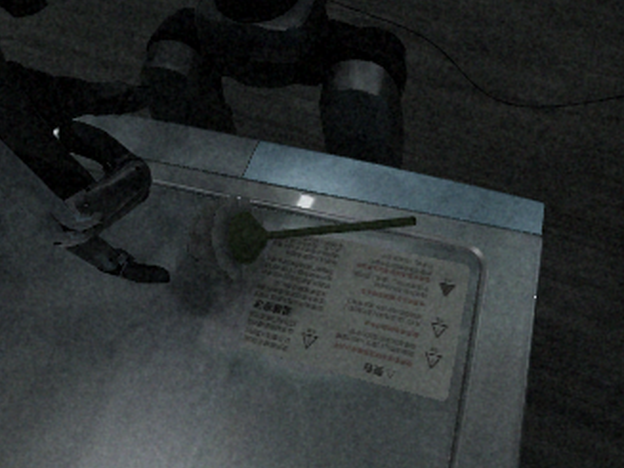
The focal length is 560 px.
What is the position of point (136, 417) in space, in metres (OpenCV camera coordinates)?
(-0.104, 0.108, 0.337)

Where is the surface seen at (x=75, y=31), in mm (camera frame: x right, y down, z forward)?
(-781, -670, 1823)

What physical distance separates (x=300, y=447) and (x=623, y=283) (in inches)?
43.87

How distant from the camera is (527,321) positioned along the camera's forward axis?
0.336m

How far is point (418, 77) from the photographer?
1558 mm

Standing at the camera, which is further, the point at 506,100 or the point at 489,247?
the point at 506,100

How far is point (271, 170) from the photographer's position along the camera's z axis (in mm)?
411

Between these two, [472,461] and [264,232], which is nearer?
[472,461]

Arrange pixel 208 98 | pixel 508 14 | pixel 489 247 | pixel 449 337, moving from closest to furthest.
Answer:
pixel 449 337 < pixel 489 247 < pixel 208 98 < pixel 508 14

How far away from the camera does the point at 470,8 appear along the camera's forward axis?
1672 mm

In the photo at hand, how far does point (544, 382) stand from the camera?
112.3cm

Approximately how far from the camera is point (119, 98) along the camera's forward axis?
1.012ft

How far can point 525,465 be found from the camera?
105.7cm

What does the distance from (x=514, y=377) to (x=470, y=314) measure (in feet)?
0.144

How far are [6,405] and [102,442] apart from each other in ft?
0.227

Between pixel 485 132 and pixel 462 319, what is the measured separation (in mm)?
1195

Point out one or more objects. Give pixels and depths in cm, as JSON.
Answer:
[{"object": "artificial flower", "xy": [233, 245], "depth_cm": 33.8}]

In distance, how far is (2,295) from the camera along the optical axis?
0.387 meters
